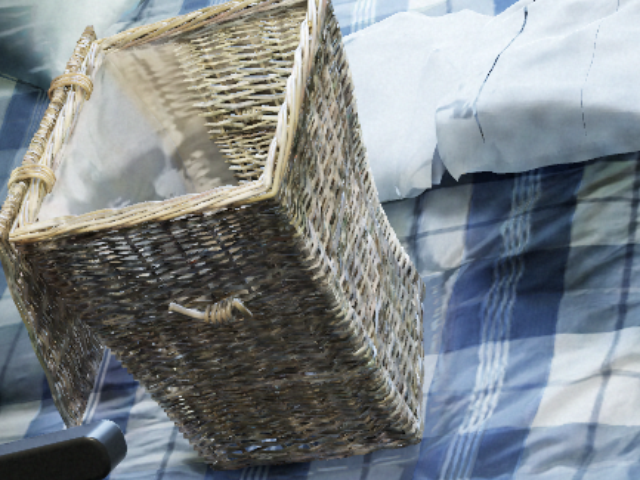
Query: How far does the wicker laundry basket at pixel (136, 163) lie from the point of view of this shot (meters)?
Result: The camera is 1.73 metres from the wicker laundry basket at pixel (136, 163).
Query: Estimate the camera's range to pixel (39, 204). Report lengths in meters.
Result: Roughly 1.54 metres from the viewpoint.
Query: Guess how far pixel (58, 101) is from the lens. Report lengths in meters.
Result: Roughly 1.66 metres from the viewpoint.
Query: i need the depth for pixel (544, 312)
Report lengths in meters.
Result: 1.80 metres from the camera.
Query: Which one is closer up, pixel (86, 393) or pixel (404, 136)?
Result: Pixel (86, 393) is closest.
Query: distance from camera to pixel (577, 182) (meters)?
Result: Pixel (577, 182) sits about 1.95 metres away.
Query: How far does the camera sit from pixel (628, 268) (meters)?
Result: The camera is 1.82 metres from pixel (628, 268).
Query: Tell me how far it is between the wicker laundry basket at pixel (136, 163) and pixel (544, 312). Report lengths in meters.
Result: ~0.55 metres
